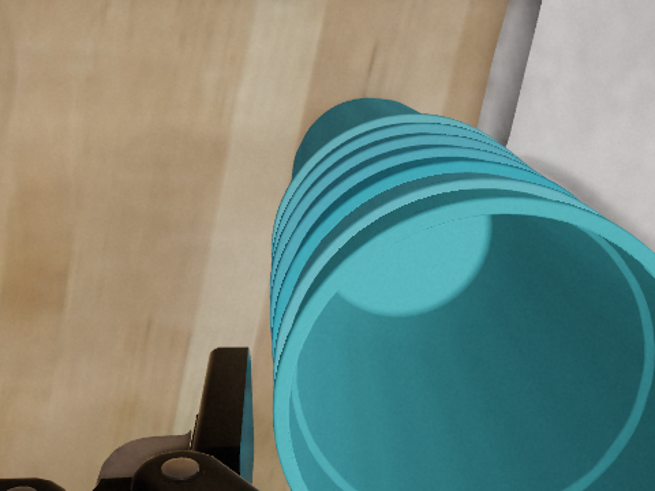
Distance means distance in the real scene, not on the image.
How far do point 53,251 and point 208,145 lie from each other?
7.6 cm

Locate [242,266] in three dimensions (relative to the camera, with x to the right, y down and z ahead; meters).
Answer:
(-0.035, 0.009, 0.366)

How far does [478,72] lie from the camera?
13.76 inches

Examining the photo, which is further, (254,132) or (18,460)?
(18,460)

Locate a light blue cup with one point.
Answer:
(311, 240)

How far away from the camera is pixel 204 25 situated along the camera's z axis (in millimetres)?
338

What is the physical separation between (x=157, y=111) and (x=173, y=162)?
0.069 feet

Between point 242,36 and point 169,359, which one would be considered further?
point 169,359

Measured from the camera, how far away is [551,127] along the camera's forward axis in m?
0.341

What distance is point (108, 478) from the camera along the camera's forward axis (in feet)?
0.388

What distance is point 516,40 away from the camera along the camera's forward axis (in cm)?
34.5

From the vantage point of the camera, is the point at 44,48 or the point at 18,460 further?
the point at 18,460

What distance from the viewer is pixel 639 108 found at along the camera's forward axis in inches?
13.86

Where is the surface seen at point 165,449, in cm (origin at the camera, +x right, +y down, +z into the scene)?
(-2.2, 2.8, 12.4)

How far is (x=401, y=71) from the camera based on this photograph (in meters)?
0.347

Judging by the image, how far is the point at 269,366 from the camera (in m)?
0.379

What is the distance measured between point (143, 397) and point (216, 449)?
270 millimetres

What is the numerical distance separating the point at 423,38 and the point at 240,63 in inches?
2.76
